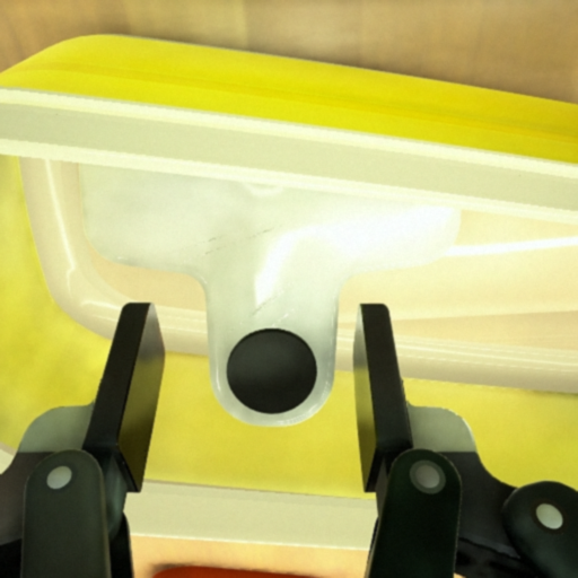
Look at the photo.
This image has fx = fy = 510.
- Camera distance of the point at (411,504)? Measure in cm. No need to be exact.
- 8 cm
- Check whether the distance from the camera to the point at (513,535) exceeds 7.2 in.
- nope
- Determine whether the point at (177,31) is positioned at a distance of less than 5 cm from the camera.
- nope
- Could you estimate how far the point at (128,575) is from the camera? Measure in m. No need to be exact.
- 0.09 m
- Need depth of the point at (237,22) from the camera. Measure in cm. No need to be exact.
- 11 cm
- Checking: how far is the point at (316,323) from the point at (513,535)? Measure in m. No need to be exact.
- 0.06 m
